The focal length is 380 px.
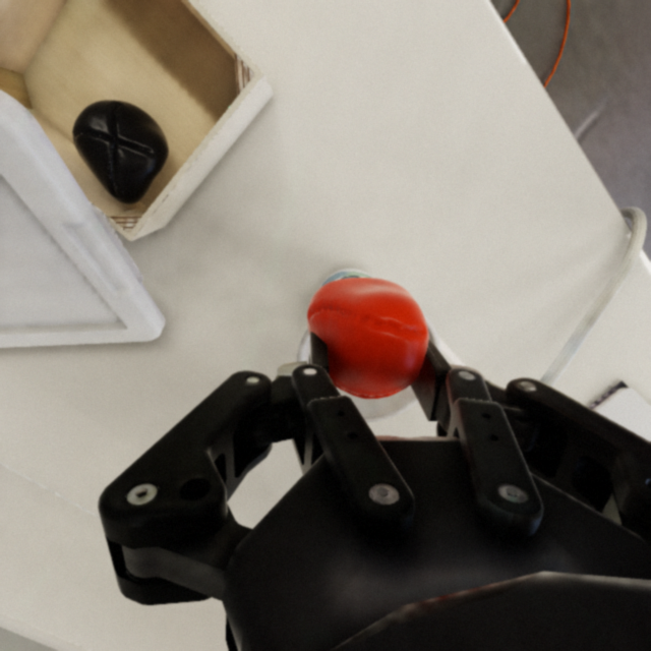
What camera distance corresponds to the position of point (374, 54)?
10.38 inches

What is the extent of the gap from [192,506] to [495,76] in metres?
0.33

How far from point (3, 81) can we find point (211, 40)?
0.13 m

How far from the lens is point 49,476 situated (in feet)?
1.30

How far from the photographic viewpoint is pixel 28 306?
28.6 centimetres

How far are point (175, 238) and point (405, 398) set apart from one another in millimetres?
220

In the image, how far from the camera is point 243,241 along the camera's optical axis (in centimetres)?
31.0

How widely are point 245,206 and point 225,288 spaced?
71 millimetres

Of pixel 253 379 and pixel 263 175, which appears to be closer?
pixel 253 379

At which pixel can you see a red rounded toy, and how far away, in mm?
(388, 352), 132 mm

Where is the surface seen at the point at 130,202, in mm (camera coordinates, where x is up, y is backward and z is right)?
(82, -252, -131)

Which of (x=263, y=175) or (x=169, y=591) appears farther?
(x=263, y=175)

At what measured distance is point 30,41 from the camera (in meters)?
0.24

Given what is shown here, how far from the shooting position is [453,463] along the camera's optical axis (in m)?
0.09

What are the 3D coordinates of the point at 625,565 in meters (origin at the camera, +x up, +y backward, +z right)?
(-0.043, -0.067, 0.054)

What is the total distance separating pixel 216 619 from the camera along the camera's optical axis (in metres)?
0.44

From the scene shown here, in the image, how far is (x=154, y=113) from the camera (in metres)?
0.27

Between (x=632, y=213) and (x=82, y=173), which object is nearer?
(x=82, y=173)
